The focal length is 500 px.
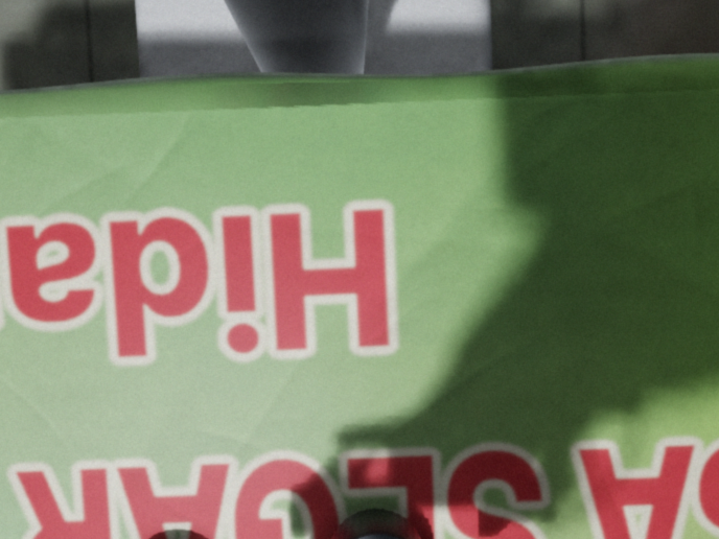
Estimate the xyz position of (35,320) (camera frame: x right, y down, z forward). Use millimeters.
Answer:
(-135, 21, 202)

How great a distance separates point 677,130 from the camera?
0.668 ft

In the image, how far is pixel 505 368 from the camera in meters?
0.21

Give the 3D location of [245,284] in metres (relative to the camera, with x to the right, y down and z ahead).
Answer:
(-0.047, 0.006, 0.203)

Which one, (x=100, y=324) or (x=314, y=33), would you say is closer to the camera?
(x=100, y=324)

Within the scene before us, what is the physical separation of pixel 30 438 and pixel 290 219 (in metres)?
0.14

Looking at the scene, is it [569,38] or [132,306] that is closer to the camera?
[132,306]

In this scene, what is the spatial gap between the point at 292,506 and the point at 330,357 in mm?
65

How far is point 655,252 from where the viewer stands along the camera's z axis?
0.675 feet

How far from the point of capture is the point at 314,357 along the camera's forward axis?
0.20m

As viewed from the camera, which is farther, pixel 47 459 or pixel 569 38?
pixel 569 38

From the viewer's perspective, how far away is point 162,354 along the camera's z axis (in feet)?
0.67

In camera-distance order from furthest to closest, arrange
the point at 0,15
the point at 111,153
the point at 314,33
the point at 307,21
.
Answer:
1. the point at 0,15
2. the point at 314,33
3. the point at 307,21
4. the point at 111,153

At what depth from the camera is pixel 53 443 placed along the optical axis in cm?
20.5

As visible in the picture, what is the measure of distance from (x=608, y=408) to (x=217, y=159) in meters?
0.19

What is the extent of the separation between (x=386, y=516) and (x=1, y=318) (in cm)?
17.9

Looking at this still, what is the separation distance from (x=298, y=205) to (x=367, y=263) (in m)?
0.04

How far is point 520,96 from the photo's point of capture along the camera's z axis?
202 mm

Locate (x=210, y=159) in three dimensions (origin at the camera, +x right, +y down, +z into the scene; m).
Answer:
(-0.061, -0.045, 0.200)

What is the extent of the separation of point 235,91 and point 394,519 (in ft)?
0.61

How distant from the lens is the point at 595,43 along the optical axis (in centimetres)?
91.4

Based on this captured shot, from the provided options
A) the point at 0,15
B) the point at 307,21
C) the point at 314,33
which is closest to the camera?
the point at 307,21

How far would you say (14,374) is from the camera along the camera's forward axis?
20.3cm
